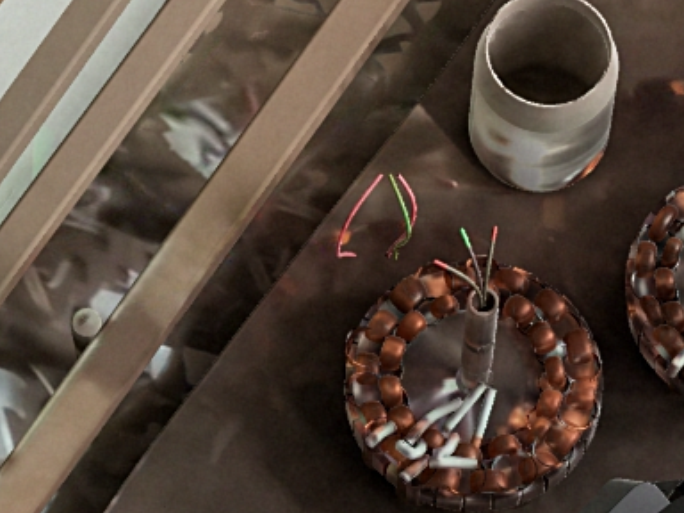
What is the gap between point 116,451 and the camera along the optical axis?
3946 millimetres

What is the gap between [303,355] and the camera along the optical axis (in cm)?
393.7

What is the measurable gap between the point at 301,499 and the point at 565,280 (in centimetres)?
19.1

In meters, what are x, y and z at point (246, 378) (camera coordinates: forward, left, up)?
(3.931, 0.051, -0.065)

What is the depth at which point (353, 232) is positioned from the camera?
3.965 metres

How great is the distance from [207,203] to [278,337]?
3.75 inches

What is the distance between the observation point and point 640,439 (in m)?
3.923

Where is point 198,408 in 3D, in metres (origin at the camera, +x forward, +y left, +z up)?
(3.924, 0.077, -0.081)

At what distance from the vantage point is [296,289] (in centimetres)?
395.1

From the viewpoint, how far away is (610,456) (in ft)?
12.858

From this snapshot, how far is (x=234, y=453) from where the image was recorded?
391.5cm

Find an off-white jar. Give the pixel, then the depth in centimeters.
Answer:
(531, 132), 389.6 centimeters

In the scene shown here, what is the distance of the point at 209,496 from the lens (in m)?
3.905

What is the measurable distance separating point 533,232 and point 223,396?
193mm
